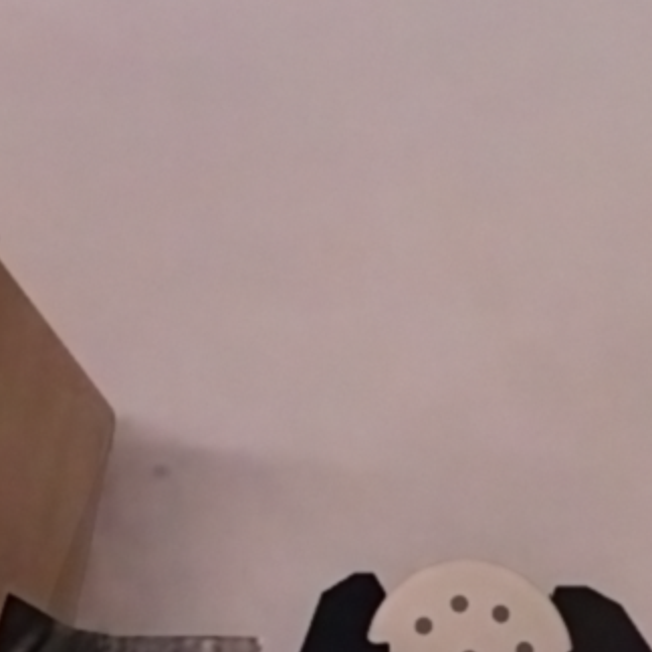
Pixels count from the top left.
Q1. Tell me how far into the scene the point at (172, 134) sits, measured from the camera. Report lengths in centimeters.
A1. 25.1cm

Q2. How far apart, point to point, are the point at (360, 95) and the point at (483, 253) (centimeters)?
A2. 5.8cm

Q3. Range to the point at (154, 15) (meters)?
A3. 0.272m

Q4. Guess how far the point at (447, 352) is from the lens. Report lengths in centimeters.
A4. 21.5cm

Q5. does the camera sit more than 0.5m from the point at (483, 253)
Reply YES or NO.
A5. NO

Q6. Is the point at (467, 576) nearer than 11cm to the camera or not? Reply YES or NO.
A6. NO

